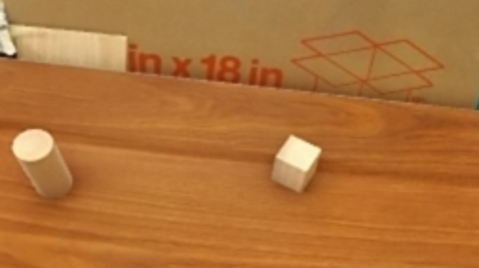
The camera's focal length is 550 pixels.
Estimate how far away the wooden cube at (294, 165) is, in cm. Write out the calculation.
True size ≈ 4.0 cm
Opposite edges: (284, 186), (306, 142)
Size in pixels = sqrt((306 - 284)^2 + (186 - 142)^2) = 49 px
Depth = focal length * true size / size in pixels = 550 * 4.0 / 49 = 44.9 cm
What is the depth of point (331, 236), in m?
0.413
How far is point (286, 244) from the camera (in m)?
0.408
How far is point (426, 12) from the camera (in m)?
0.498
